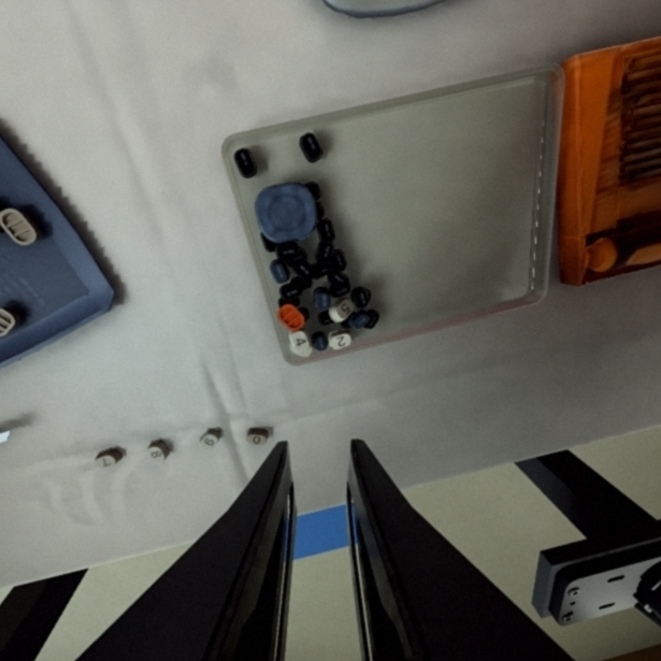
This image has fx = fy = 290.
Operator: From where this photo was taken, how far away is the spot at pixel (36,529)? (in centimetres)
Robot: 15.0
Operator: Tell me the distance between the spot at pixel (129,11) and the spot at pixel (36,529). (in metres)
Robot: 0.236
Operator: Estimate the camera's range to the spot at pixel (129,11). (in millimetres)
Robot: 93
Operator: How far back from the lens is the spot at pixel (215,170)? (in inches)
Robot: 4.3
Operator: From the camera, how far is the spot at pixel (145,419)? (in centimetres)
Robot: 13.8
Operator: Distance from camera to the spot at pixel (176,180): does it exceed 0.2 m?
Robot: nope
